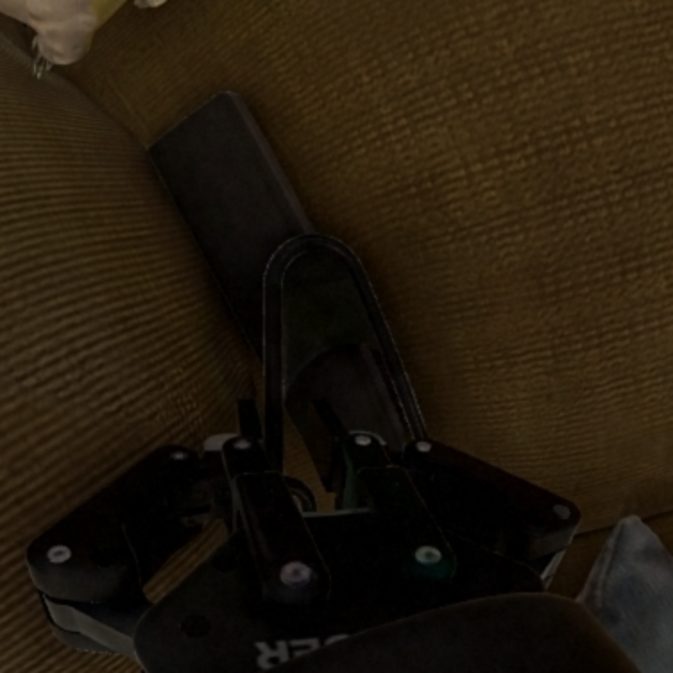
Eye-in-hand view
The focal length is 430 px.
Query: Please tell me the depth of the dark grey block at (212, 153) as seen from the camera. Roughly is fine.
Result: Around 16 cm
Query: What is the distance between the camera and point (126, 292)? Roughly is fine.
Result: Around 13 cm
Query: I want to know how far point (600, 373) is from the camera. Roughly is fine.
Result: Around 15 cm
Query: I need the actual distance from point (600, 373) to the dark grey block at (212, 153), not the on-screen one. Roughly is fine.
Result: Around 18 cm
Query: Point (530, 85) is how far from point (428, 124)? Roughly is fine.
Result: Around 4 cm
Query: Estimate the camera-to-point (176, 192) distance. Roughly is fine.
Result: Around 18 cm
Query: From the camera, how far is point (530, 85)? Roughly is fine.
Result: Around 12 cm
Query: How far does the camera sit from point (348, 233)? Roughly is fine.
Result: Around 18 cm
